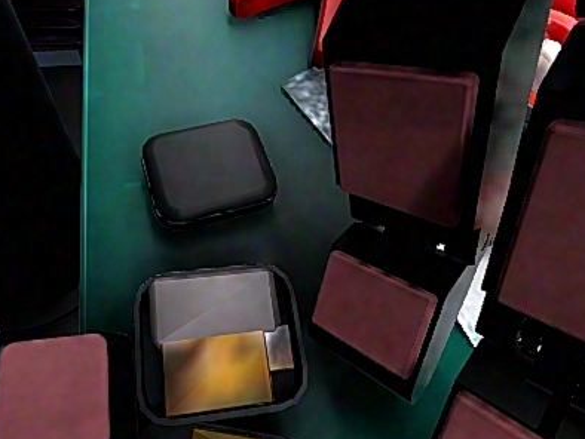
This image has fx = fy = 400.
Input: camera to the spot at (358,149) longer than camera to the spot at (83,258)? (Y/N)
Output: N
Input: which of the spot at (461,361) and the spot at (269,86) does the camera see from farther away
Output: The spot at (269,86)
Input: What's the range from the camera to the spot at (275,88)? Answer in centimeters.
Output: 15.6 cm
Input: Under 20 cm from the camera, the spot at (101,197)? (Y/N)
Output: Y
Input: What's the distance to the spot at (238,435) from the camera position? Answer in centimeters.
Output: 9.2 cm
